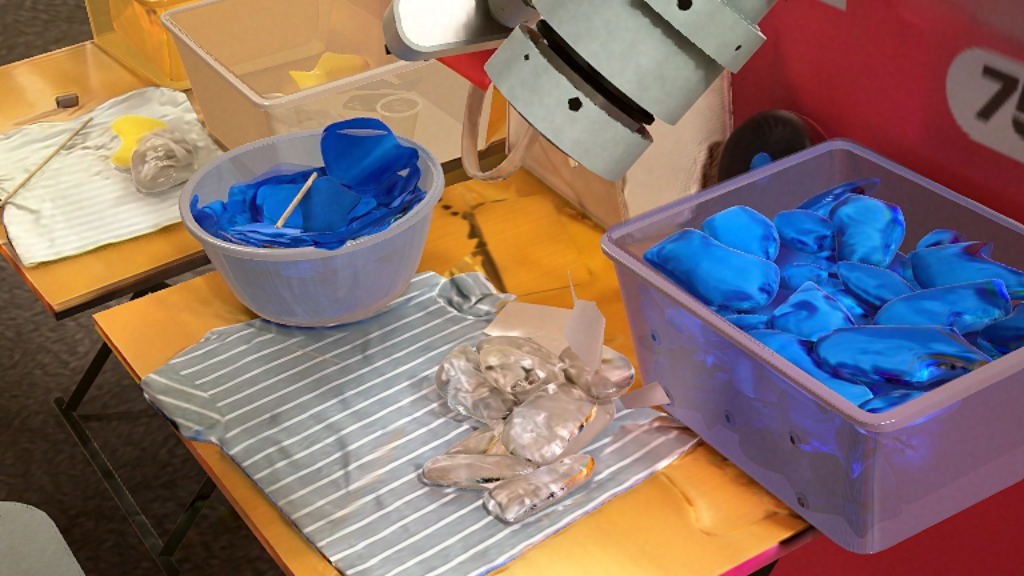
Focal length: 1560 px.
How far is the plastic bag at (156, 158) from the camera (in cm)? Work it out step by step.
Physical span ≈ 6.9 cm
Endpoints: (130, 164), (193, 150)
Span in the image = sqrt((193 - 130)^2 + (164 - 150)^2) = 65 px
Distance = focal length * physical span / span in the image = 1560 * 6.9 / 65 = 165.6 cm
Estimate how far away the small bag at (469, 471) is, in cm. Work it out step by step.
Physical span ≈ 8.4 cm
Endpoints: (421, 471), (532, 471)
Span in the image = 532 - 421 = 111 px
Distance = focal length * physical span / span in the image = 1560 * 8.4 / 111 = 118.1 cm
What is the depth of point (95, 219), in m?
1.659
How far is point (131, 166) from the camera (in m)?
1.721
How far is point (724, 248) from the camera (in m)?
1.206
